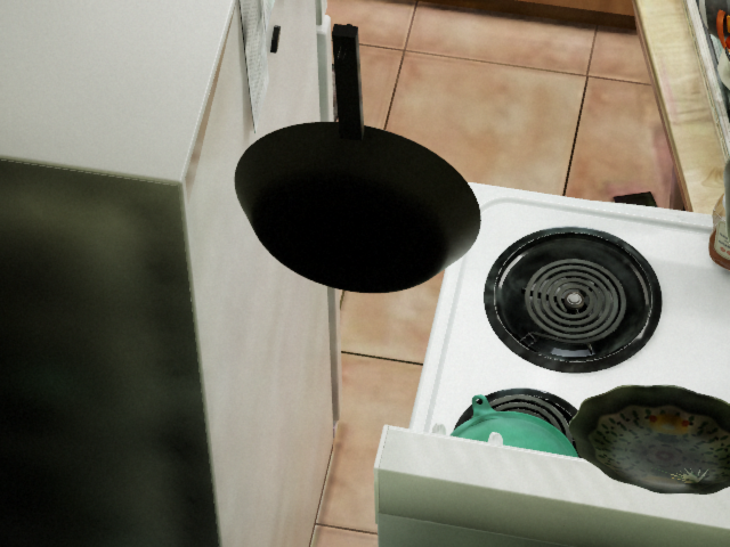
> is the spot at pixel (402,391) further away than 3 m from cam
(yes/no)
Yes.
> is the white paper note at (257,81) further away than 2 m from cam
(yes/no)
Yes.
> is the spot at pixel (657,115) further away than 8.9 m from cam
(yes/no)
No.
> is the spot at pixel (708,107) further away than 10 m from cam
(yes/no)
No.
